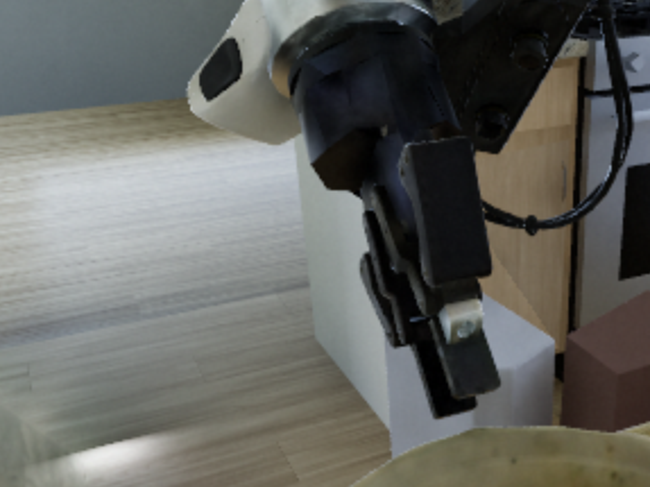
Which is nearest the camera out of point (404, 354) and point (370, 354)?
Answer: point (404, 354)
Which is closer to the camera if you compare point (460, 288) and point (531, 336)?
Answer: point (460, 288)
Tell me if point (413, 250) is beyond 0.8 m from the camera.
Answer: no
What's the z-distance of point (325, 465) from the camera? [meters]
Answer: 2.02 m
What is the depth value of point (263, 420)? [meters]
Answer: 2.24 m
